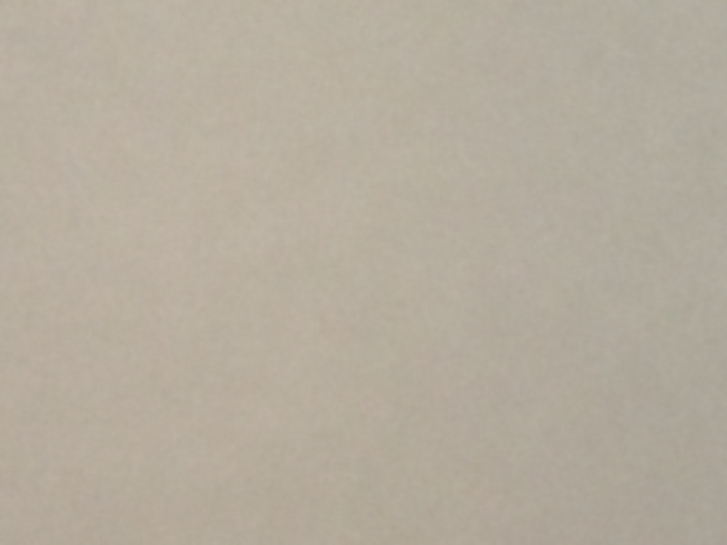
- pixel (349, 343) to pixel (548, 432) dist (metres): 0.09
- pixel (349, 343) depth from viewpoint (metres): 1.46
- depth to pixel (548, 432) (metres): 1.50
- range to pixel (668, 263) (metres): 1.49
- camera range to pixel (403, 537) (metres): 1.50
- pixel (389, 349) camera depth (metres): 1.47
